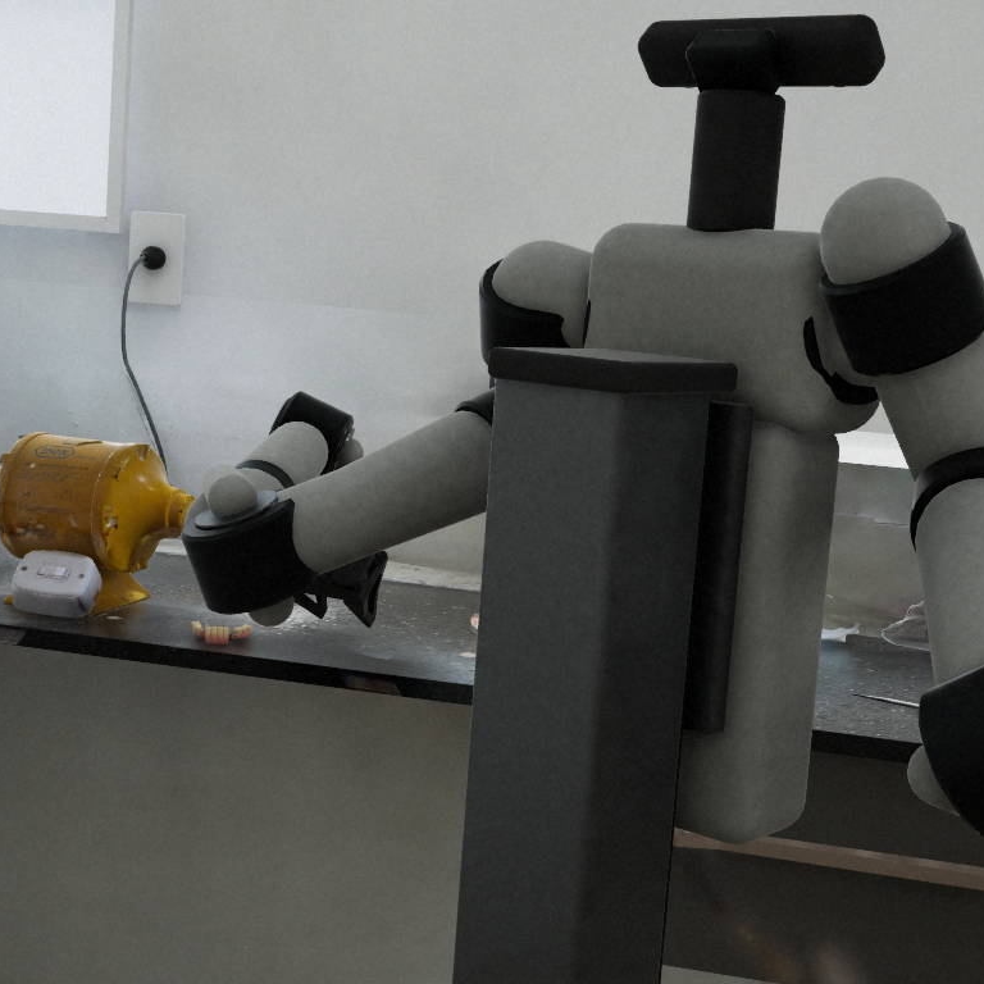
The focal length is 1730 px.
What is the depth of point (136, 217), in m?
2.187
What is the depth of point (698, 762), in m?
1.167
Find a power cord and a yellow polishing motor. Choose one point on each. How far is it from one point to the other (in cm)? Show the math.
Power cord: at (155, 258), depth ≈ 216.6 cm
Yellow polishing motor: at (76, 510), depth ≈ 179.9 cm
Offset in the image plane ≈ 31.2 cm
Depth offset = 216.6 − 179.9 = 36.7 cm
Distance = √(offset in the image plane² + depth offset²) = √(31.2² + 36.7²) = 48.2 cm
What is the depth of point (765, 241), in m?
1.133
